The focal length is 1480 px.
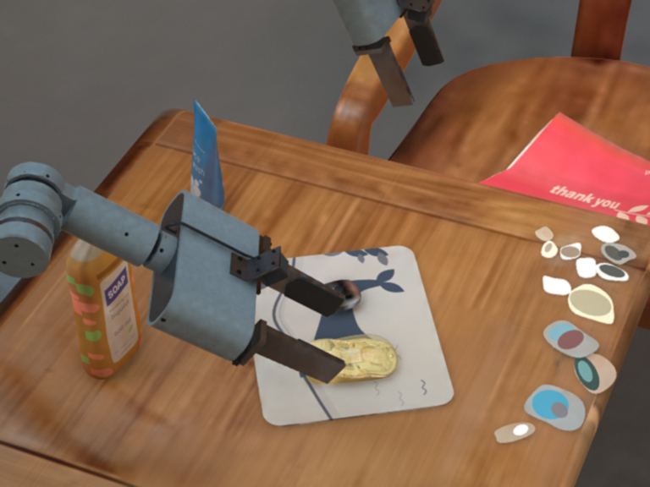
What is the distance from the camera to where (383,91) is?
2.11 m

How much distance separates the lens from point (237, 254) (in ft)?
4.42

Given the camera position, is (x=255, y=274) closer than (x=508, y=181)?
Yes

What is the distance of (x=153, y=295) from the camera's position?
1310 millimetres

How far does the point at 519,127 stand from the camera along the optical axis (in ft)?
7.50

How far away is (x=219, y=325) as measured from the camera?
1284mm

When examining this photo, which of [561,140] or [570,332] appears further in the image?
[561,140]

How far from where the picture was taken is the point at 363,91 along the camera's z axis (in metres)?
2.07

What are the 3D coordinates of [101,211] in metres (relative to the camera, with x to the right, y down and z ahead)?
(-0.193, -0.027, 1.283)

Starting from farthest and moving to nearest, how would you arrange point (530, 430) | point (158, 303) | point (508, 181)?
point (508, 181) > point (530, 430) > point (158, 303)

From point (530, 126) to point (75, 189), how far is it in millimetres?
1145

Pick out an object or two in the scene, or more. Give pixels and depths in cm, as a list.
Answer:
- blue sticker (562, 402): 162.3 cm
- blue tube (207, 172): 179.1 cm
- white sticker (560, 284): 176.2 cm
- orange soap bottle (98, 315): 159.4 cm

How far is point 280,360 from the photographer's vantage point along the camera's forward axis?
134.7cm

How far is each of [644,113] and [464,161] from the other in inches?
12.17

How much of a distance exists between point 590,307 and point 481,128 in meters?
0.61

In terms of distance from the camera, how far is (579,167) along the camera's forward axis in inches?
83.67

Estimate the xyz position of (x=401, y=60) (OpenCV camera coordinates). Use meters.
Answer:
(0.110, -0.264, 2.141)

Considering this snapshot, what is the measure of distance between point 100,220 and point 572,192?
3.192 ft
